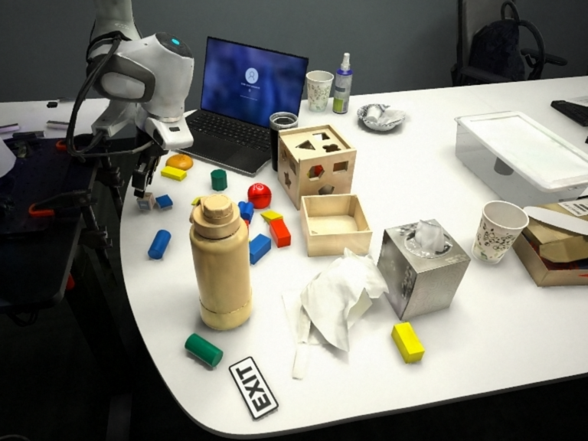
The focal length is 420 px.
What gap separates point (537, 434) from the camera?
131.4 centimetres

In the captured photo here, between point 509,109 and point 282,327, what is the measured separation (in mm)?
1215

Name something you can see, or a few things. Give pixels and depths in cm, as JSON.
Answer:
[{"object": "wooden box", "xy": [331, 214], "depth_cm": 98.9}, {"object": "wooden shape sorter cube", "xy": [334, 146], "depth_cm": 103.9}, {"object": "yellow block", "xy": [413, 350], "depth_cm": 69.4}, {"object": "white crumpled napkin", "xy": [341, 295], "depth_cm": 73.7}, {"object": "paper cup", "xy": [507, 223], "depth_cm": 88.7}, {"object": "tan bottle", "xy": [227, 259], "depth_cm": 63.3}]

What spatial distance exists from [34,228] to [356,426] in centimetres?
107.4

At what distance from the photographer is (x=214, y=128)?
1.269 metres

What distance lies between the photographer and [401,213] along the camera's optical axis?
3.323 ft

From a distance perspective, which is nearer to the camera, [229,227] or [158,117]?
[229,227]

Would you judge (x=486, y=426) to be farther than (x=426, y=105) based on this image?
No

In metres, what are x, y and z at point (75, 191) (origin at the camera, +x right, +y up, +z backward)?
(-0.378, 0.050, -0.731)

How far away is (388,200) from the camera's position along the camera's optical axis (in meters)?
1.050

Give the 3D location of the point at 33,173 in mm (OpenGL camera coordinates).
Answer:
(-505, 91, -820)

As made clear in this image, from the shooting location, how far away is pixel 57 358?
4.756 ft

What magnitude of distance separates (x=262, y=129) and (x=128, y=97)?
22.45 inches

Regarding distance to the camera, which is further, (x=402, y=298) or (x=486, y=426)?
(x=486, y=426)

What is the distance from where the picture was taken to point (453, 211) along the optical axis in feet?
3.370

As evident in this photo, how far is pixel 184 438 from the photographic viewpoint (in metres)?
1.267

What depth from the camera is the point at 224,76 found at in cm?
129.7

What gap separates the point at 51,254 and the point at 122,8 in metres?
0.448
